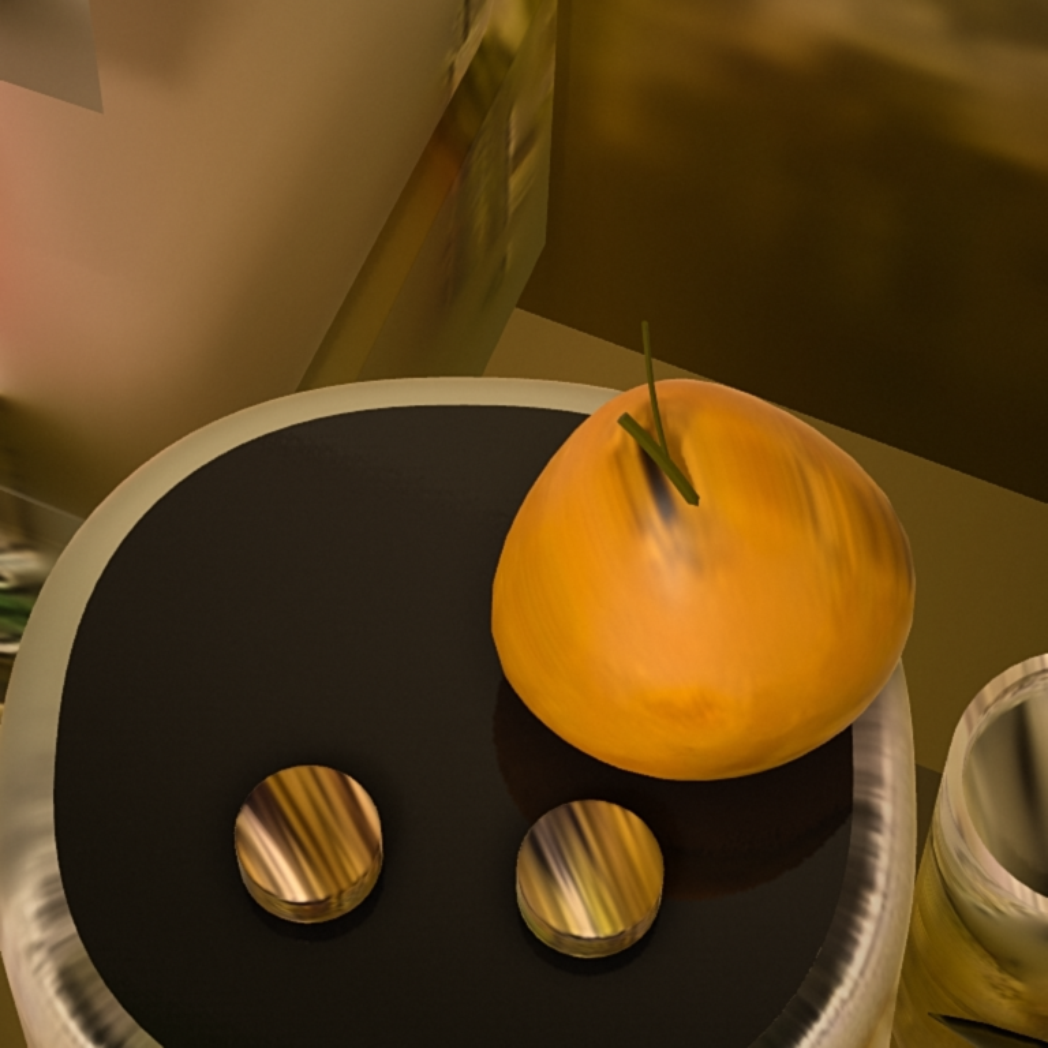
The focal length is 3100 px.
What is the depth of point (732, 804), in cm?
73.7
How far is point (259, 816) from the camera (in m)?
0.720
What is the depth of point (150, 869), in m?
0.729
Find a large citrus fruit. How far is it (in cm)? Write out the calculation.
Pixel: (680, 624)
Opposite edges: (535, 481), (869, 704)
Apparent size = √((869 − 535)² + (704 − 481)²) = 402 px
Actual size ≈ 9.1 cm
Distance = focal length × actual size / apparent size = 3100 × 9.1 / 402 = 70.2 cm
